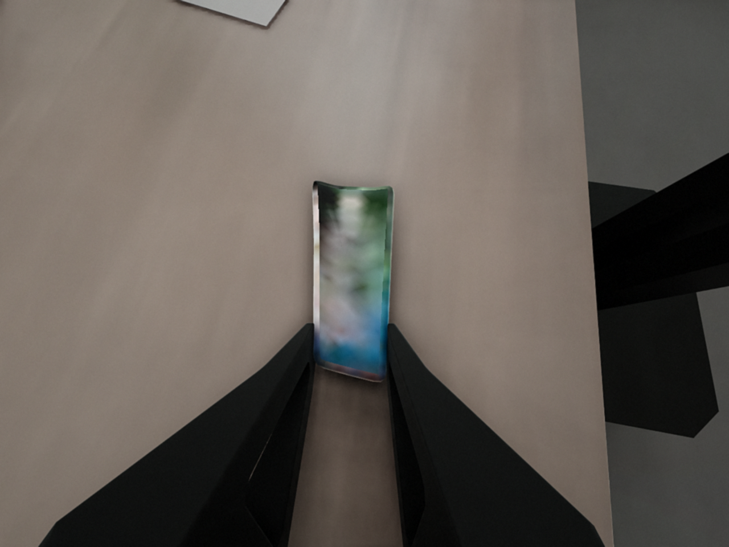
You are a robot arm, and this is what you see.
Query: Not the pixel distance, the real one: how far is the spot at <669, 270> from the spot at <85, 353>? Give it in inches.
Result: 25.1 inches
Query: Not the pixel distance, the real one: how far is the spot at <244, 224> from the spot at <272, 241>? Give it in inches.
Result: 0.7 inches
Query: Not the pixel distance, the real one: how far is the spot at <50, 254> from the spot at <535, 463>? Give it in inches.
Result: 9.8 inches
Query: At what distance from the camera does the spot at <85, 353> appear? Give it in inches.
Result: 4.8 inches
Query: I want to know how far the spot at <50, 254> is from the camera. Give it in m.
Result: 0.136 meters
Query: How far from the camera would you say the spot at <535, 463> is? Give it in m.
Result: 0.108 meters
